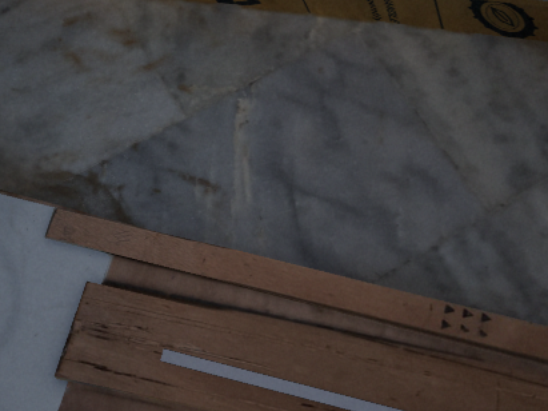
How much distance lies between the wooden plank seen at (110, 324) and point (470, 394), point to point? 46.7 centimetres
How far back from the lens is the narrow wooden strip seen at (90, 236)? 117.1 centimetres
At what distance from the camera does the wooden plank seen at (110, 324) appear? 111.1 centimetres
Checking: how far is point (210, 343) from my camera right now? 110.4 centimetres
Depth reading at point (294, 298)? 114.3 centimetres
What's the distance to point (470, 394) from the camera position? 108.7 centimetres
